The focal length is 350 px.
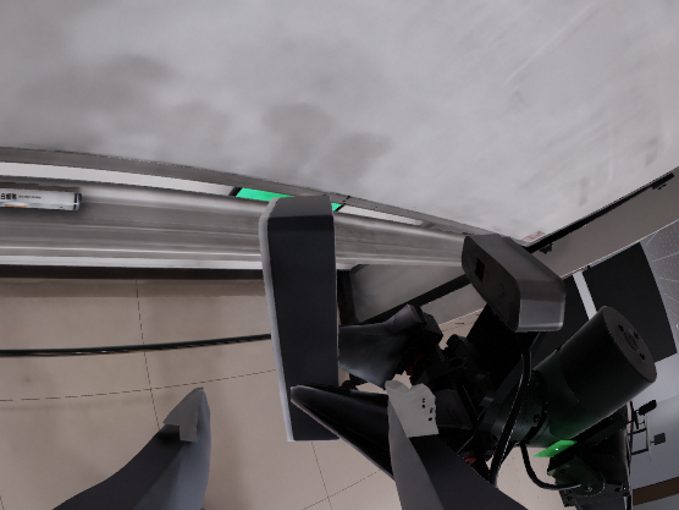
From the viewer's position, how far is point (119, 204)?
10.79 inches

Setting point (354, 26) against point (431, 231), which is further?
point (431, 231)

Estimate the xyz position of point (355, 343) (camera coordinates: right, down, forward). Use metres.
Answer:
(0.010, 0.053, 0.209)

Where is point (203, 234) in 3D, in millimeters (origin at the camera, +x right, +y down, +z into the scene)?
(-132, -21, 323)

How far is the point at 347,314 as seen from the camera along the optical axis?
5.296 feet

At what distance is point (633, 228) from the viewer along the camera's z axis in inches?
35.40

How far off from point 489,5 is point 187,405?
0.29 meters

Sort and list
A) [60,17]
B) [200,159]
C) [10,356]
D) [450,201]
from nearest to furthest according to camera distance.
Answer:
[60,17] < [200,159] < [450,201] < [10,356]

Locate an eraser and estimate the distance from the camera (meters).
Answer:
[310,310], 0.141 meters

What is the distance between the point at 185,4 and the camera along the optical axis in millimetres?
150

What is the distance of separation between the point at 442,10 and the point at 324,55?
9.1cm

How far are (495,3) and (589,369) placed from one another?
0.25 m

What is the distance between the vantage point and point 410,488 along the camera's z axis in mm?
71

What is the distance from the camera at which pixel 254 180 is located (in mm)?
343

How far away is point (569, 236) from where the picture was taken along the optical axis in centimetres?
107.2

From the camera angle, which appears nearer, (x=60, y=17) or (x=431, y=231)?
(x=60, y=17)

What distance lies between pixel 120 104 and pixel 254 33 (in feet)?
0.35

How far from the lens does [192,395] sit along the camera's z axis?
8.5 centimetres
